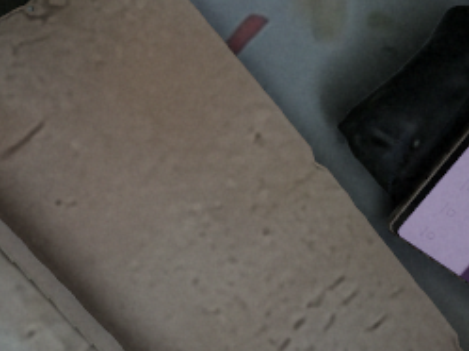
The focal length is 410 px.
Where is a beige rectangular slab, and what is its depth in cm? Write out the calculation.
Location: (113, 51)
Endpoints: (120, 346), (329, 173)
Span in the image = √((329 − 120)² + (346 − 173)²) = 271 px
Real span ≈ 11.5 cm
Distance from the camera = focal length × real span ÷ span in the image = 410 × 11.5 ÷ 271 = 17.4 cm
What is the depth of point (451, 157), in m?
0.18
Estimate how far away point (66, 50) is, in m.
0.17
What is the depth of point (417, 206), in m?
0.19
